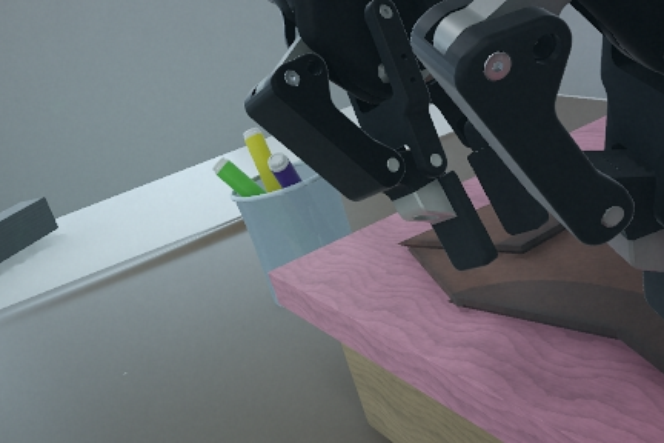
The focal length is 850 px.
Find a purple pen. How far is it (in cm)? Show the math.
Position in the image: (278, 166)
Edge pixels: (272, 153), (292, 184)
Apparent size = √((292 − 272)² + (184 − 153)²) = 37 px
Physical size ≈ 2.9 cm
Distance from the camera = focal length × physical size ÷ apparent size = 850 × 2.9 ÷ 37 = 66.6 cm
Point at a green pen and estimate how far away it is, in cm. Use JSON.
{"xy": [228, 173], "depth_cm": 69.8}
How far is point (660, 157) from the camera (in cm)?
18.3
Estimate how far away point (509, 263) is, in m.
0.365
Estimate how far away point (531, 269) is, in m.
0.352
